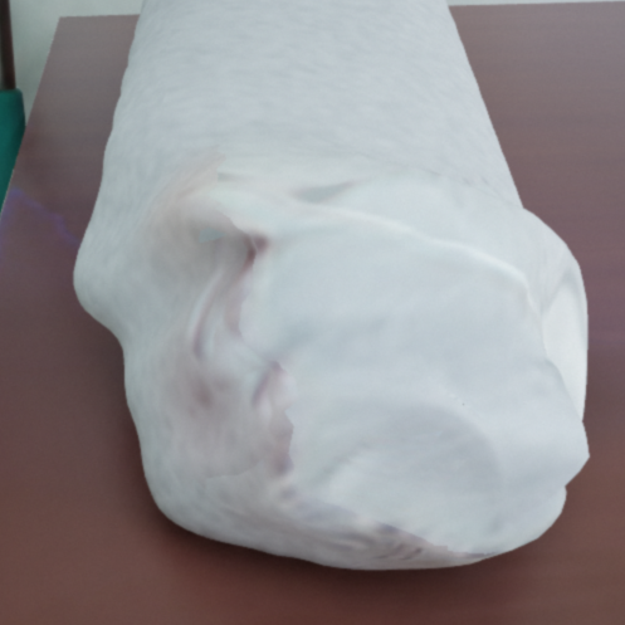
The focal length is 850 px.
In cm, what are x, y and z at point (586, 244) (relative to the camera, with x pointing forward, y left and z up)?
(33.7, -10.7, 2.6)

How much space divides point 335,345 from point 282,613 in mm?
77

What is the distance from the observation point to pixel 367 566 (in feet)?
0.658

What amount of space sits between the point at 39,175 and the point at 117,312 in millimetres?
178

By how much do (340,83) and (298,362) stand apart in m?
0.101

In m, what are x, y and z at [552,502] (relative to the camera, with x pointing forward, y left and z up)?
(0.177, -0.051, -0.040)

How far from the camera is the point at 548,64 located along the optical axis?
0.475m

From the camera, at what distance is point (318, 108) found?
0.229 metres

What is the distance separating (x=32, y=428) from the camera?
0.257 m

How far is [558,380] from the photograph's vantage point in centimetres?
17.7

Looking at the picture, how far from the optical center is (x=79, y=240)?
33.8cm

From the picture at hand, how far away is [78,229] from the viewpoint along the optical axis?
1.131ft

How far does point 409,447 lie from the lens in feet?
0.547

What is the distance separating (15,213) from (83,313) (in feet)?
0.253
